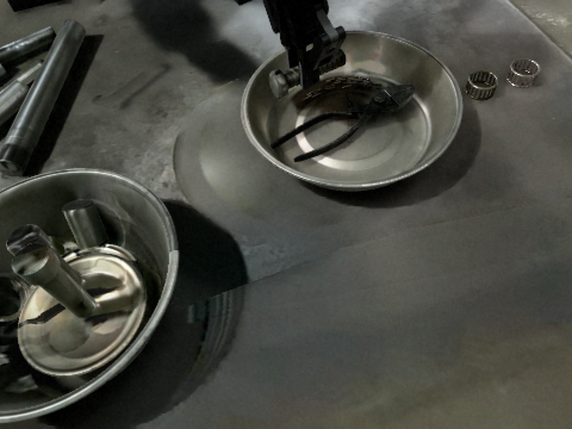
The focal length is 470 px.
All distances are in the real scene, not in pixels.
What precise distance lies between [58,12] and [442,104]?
59.6 centimetres

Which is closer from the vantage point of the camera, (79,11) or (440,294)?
(440,294)

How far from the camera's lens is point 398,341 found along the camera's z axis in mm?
408

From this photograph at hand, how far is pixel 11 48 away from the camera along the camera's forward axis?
66.0 cm

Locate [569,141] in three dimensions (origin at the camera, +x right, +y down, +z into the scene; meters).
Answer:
(0.308, -0.080, 0.511)

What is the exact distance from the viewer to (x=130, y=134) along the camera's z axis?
0.58 meters

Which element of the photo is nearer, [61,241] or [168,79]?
[61,241]

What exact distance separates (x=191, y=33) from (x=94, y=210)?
1.110 ft

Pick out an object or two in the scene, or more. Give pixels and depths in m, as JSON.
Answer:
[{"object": "shiny metal dish", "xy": [86, 346], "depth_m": 0.401}]

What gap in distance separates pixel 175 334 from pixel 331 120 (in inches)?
11.44

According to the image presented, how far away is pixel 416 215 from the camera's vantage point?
47.7 cm

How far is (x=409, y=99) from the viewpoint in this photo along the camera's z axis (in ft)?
1.79

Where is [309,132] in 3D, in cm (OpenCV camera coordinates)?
(2.7, -9.3, 54.2)

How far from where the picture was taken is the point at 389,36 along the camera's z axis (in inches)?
22.13

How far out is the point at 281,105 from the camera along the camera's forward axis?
57.6cm

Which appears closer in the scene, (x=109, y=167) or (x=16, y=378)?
(x=16, y=378)

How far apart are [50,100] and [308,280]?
402 mm

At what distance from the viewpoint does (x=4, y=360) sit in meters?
0.43
